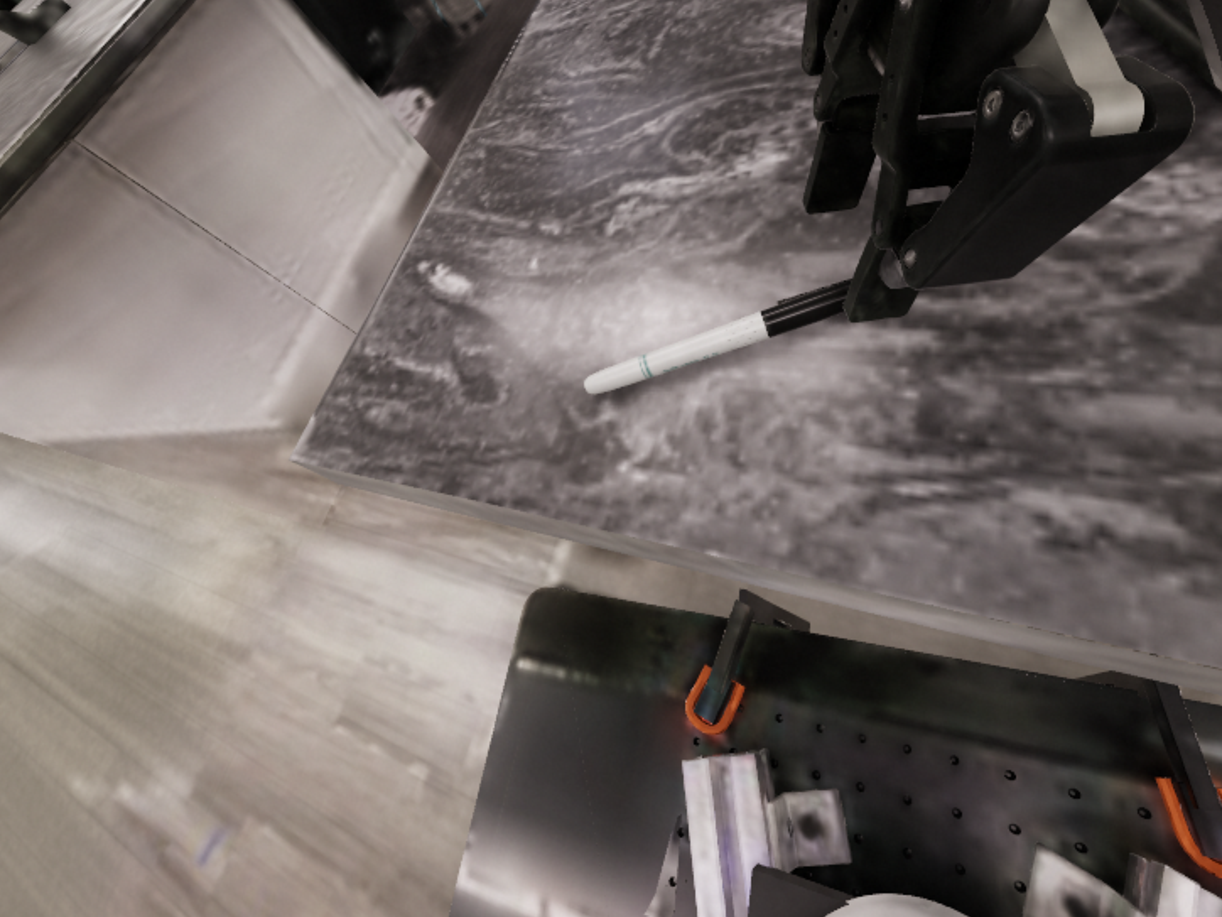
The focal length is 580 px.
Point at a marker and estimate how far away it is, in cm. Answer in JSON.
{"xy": [736, 333], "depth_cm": 24.7}
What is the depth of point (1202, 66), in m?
0.226
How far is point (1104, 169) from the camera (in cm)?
10.8
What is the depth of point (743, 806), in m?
0.327
